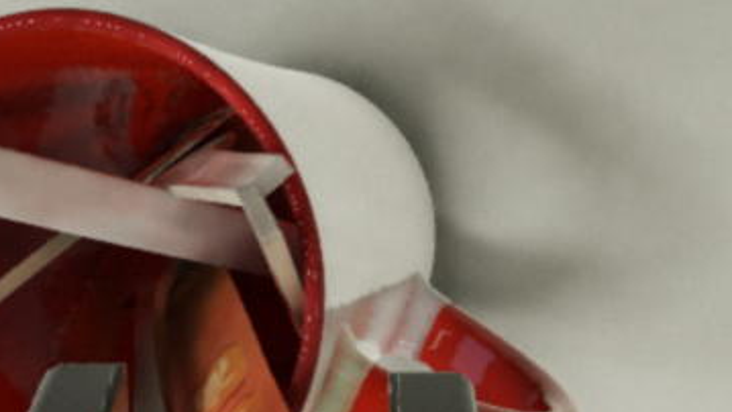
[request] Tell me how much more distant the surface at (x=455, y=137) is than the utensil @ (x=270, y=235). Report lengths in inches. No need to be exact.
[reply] That's about 6 inches.
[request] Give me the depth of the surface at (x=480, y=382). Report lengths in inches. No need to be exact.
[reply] The camera is 12 inches from the surface at (x=480, y=382).
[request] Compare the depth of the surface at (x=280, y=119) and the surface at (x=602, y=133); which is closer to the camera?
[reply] That's the surface at (x=280, y=119).
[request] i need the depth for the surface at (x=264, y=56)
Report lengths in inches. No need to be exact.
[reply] Maybe 14 inches.
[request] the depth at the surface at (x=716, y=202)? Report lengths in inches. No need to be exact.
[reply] Close to 13 inches.
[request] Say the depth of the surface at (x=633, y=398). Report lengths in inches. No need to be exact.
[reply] Roughly 13 inches from the viewpoint.
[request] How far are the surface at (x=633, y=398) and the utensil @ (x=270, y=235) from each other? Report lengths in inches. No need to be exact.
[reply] About 6 inches, straight-line.
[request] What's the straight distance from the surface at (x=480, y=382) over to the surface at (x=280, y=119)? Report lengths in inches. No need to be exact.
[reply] Close to 4 inches.
